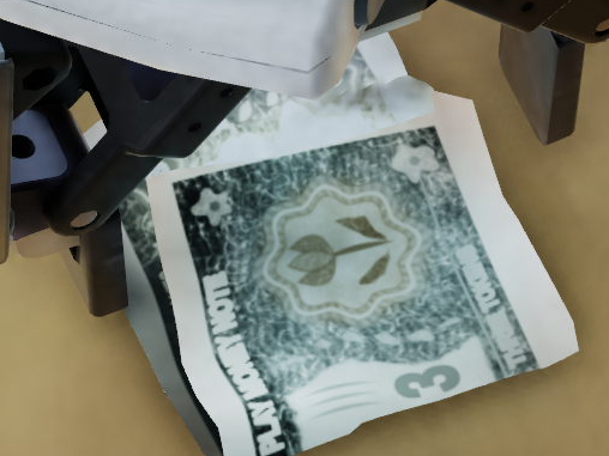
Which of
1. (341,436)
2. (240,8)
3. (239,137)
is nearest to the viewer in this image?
(240,8)

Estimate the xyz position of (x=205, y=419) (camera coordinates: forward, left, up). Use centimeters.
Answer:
(52.8, 1.8, -3.4)

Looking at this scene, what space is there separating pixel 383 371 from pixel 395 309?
0.014 meters

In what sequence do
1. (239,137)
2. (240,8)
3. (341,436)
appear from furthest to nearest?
(239,137)
(341,436)
(240,8)

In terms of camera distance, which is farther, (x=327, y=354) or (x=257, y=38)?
(x=327, y=354)

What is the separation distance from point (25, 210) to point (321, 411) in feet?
0.220

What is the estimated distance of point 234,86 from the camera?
1.564ft

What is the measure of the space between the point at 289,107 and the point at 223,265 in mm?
38

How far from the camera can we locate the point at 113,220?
509 mm

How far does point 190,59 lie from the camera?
355 millimetres

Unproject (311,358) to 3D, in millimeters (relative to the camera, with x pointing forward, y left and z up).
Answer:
(533, -1, -23)

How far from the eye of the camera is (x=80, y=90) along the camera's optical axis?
1.671 ft

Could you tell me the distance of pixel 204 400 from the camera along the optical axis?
0.530 m

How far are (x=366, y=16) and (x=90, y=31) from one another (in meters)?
0.033

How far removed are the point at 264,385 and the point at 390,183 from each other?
50 millimetres

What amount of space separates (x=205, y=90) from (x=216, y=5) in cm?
12.7

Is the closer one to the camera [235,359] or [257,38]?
[257,38]

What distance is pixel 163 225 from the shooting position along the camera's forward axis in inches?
21.52

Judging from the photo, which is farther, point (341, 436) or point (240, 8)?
point (341, 436)

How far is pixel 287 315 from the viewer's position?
21.23 inches

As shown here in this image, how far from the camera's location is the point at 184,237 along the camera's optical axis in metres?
0.546

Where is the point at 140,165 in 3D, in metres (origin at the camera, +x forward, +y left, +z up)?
(0.493, 0.027, 0.010)

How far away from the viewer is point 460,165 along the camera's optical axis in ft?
1.830
